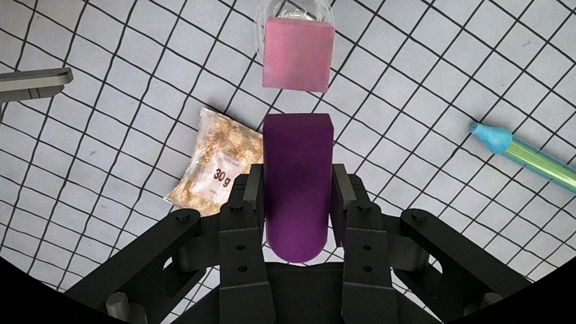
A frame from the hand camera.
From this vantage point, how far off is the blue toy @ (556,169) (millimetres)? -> I'd estimate 468 millimetres.
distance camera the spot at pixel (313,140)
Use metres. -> Close to 0.151 metres.
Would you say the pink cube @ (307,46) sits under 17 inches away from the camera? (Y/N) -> Y
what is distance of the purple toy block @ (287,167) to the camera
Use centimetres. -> I'd say 14.7 centimetres.
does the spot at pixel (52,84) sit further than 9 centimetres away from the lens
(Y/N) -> Y
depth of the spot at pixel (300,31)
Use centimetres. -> It's about 18.6 centimetres away.
